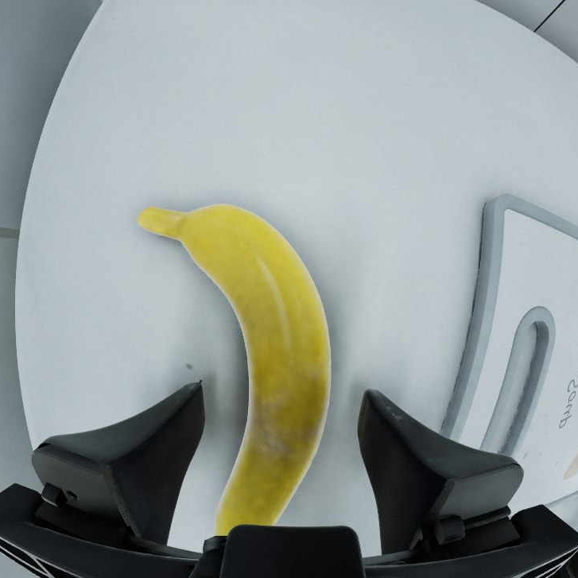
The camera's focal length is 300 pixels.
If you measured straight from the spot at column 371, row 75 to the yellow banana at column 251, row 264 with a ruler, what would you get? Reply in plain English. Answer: The 3D distance between the spot at column 371, row 75 and the yellow banana at column 251, row 264 comes to 12.8 cm.
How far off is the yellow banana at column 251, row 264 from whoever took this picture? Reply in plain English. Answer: The yellow banana at column 251, row 264 sits 10.2 cm from the camera.
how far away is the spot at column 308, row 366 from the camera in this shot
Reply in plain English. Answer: Along the camera's viewing axis, the spot at column 308, row 366 is 10.3 cm out.
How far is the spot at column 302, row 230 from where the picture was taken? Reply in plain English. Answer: The distance between the lens and the spot at column 302, row 230 is 13.6 cm.
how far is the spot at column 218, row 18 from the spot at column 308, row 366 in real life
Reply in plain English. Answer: The distance from the spot at column 308, row 366 to the spot at column 218, row 18 is 20.5 cm.
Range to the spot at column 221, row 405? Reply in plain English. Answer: The depth at the spot at column 221, row 405 is 14.0 cm.
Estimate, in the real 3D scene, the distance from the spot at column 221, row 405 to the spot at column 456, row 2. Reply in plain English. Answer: The real-world distance between the spot at column 221, row 405 and the spot at column 456, row 2 is approximately 32.7 cm.
